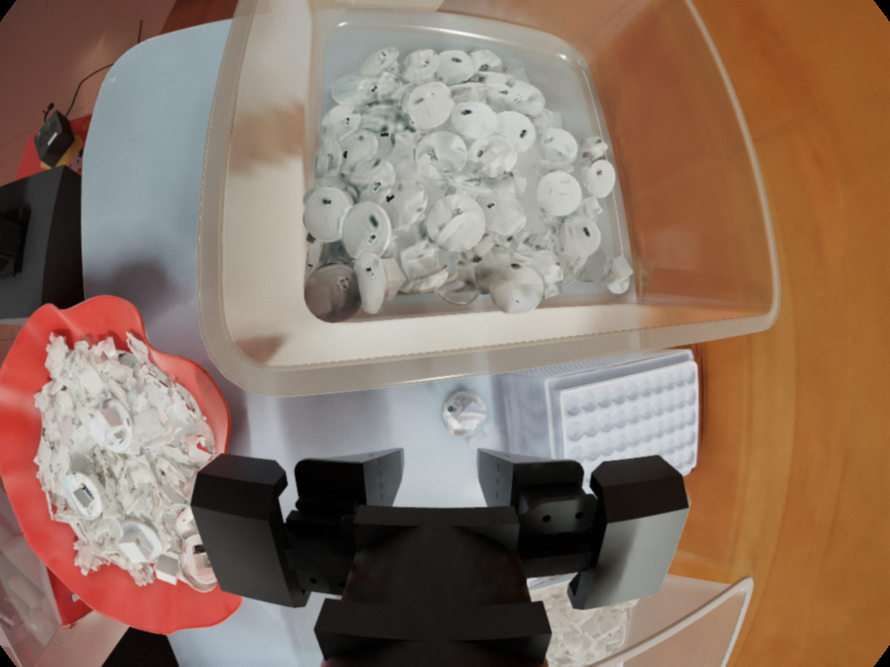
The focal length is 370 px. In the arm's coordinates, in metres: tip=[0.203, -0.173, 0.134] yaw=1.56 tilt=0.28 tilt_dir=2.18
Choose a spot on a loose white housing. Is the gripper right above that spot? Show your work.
Loose white housing: at (469, 404)
Where the gripper would land: (424, 433)
Gap right in the image ~ 0.029 m
Gap up in the image ~ 0.022 m
Image right, in the arm's axes = (cos(yaw), sin(yaw)) = (cos(1.56), sin(1.56)) = (0.011, 1.000)
Image up, in the arm's axes = (-sin(yaw), cos(yaw)) = (-1.000, 0.011)
Move = gap right * image right + gap up * image up = 0.029 * (0.011, 1.000) + 0.022 * (-1.000, 0.011) = (-0.022, 0.029) m
Target = tip + move = (0.203, -0.173) + (-0.022, 0.029) = (0.181, -0.144) m
Length of the move = sqrt((-0.022)**2 + 0.029**2) = 0.036 m
Lined up (within 0.02 m)? 0.036 >= 0.02, so no
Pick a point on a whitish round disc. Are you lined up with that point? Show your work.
Whitish round disc: at (441, 150)
Where the gripper would land: (424, 433)
Gap right in the image ~ 0.003 m
Gap up in the image ~ 0.183 m
Image right, in the arm's axes = (cos(yaw), sin(yaw)) = (cos(1.56), sin(1.56)) = (0.011, 1.000)
Image up, in the arm's axes = (-sin(yaw), cos(yaw)) = (-1.000, 0.011)
Move = gap right * image right + gap up * image up = 0.003 * (0.011, 1.000) + 0.183 * (-1.000, 0.011) = (-0.183, 0.005) m
Target = tip + move = (0.203, -0.173) + (-0.183, 0.005) = (0.020, -0.168) m
Length of the move = sqrt((-0.183)**2 + 0.005**2) = 0.183 m
Lined up (within 0.02 m)? 0.183 >= 0.02, so no
